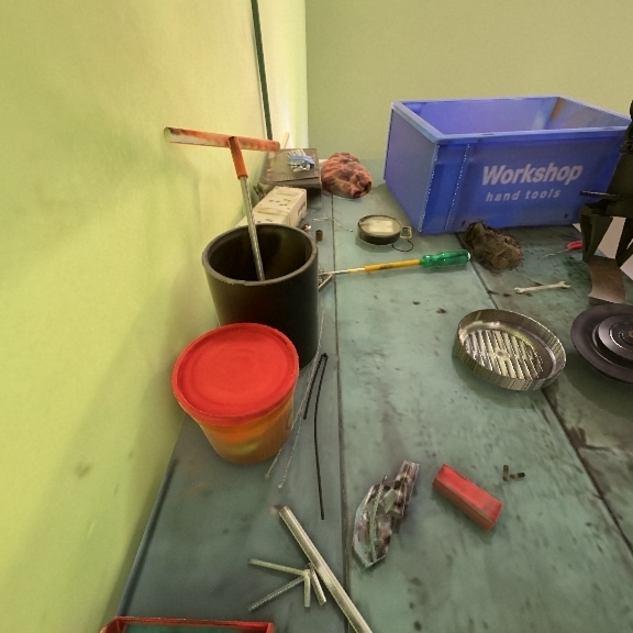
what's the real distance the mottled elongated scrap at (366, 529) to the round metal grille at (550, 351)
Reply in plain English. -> The 3D distance between the mottled elongated scrap at (366, 529) and the round metal grille at (550, 351) comes to 12.1 inches.
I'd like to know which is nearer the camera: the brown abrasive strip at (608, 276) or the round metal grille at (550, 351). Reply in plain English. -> Comparing how far the brown abrasive strip at (608, 276) and the round metal grille at (550, 351) are from the camera, the nearer is the round metal grille.
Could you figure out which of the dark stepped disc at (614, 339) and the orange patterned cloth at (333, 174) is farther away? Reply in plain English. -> Ranking the dark stepped disc at (614, 339) and the orange patterned cloth at (333, 174) by depth, the farther comes out as the orange patterned cloth.
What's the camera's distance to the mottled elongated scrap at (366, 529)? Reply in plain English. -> The depth of the mottled elongated scrap at (366, 529) is 10.9 inches.
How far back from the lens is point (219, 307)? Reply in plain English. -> The picture puts point (219, 307) at a depth of 13.8 inches.
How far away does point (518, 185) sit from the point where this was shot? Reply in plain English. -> Along the camera's viewing axis, point (518, 185) is 23.6 inches out.
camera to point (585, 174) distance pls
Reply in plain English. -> The distance between the lens and point (585, 174) is 23.7 inches.
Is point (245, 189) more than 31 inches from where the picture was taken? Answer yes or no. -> No
